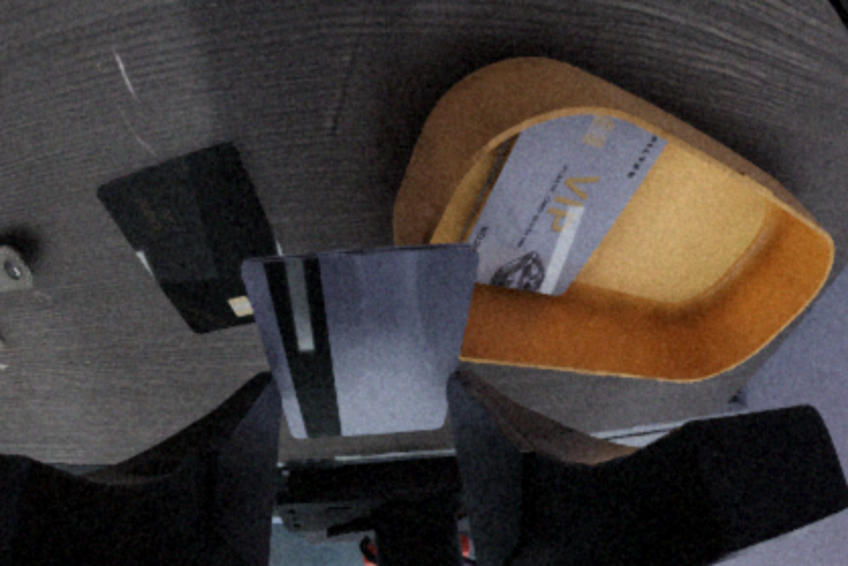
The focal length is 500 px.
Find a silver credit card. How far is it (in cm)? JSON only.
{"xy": [360, 317], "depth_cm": 12.4}
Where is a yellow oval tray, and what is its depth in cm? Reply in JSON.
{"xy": [658, 270], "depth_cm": 19.7}
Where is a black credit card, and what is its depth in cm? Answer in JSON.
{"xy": [197, 191], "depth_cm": 15.6}
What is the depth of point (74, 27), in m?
0.103
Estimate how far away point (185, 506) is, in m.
0.075
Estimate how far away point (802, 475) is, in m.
0.034
